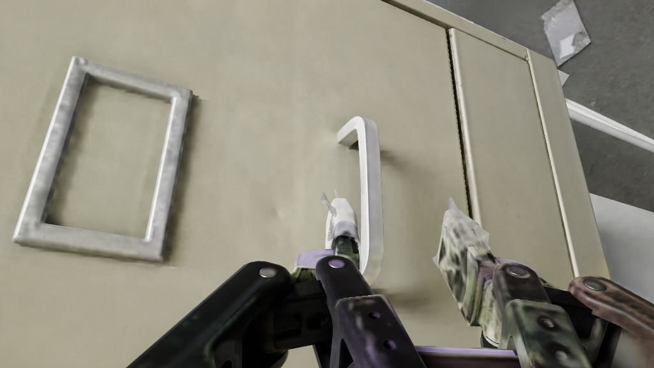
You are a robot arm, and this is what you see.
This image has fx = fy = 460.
Query: With depth held fixed, what translation aligns the gripper with the point at column 191, row 30?
Result: Adjust 9.9cm to the left and 7.1cm up.
Query: tell me up or down in the wrist image to point at the point at column 287, row 234
Result: Down, in its own frame.
Query: How far must the fingertips go to be at the point at column 244, row 214?
Result: That's about 7.8cm.
Query: How much does the wrist need to advance for the fingertips to be even with the point at column 191, row 30?
Result: That'd be 9.9cm.
Query: Tool tip moves 10cm along its heading. Still short of the point at column 287, row 234 afterwards? Answer yes or no.
Result: No
